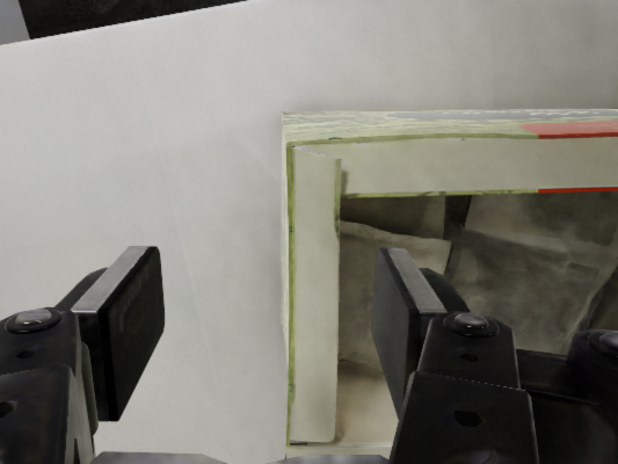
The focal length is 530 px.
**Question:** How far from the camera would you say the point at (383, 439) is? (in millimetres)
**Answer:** ~234 millimetres

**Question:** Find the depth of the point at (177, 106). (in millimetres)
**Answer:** ~297 millimetres

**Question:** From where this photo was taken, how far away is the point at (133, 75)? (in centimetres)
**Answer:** ~29.1 centimetres

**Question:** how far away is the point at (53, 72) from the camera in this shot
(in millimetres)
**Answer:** ~287 millimetres

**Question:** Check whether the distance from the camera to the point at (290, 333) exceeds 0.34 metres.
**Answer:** no

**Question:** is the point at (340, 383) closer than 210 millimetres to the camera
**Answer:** no

